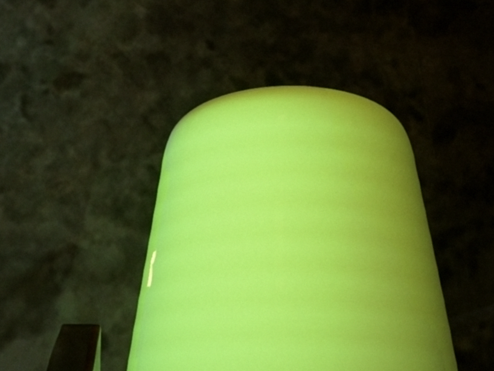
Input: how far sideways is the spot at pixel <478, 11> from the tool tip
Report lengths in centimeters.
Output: right 7.1cm
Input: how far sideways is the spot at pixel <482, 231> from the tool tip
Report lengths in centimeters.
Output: right 6.7cm
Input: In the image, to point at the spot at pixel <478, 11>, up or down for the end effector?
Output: up
